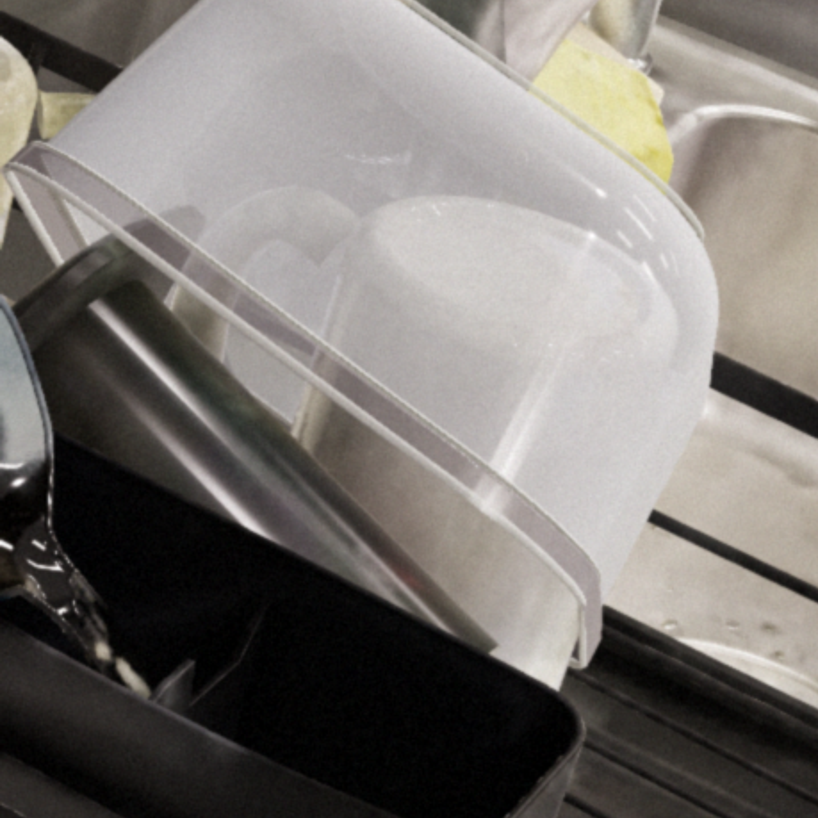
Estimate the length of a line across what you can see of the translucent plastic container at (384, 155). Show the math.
Physical size ≈ 15.6 cm
Edge pixels: (142, 53), (673, 467)
Size in pixels = √((673 - 142)² + (467 - 53)²) = 673 px
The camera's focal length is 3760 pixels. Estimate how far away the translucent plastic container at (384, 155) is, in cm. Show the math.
Distance from the camera = focal length × physical size / size in pixels = 3760 × 15.6 / 673 = 87.2 cm
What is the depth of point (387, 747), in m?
0.756
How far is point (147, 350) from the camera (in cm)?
84.7
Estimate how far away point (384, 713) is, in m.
0.753
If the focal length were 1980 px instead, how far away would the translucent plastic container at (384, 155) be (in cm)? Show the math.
Distance from the camera = focal length × physical size / size in pixels = 1980 × 15.6 / 673 = 45.9 cm
